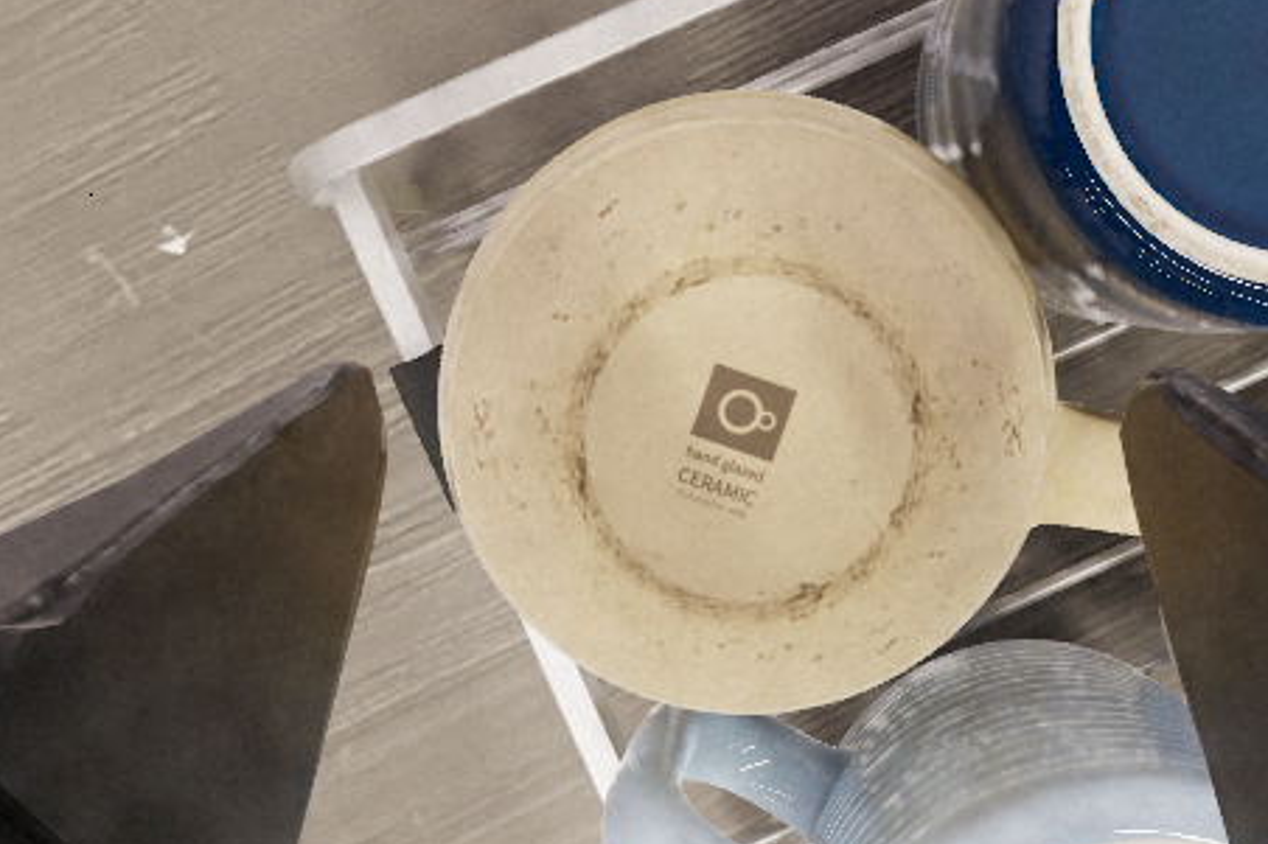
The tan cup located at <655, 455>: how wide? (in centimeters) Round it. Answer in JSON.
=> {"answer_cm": 9}
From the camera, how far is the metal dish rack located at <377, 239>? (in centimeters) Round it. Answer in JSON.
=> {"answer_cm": 23}
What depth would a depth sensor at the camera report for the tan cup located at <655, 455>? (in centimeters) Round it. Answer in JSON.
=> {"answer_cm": 17}
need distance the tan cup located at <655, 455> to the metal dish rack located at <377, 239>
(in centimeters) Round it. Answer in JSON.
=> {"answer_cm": 9}
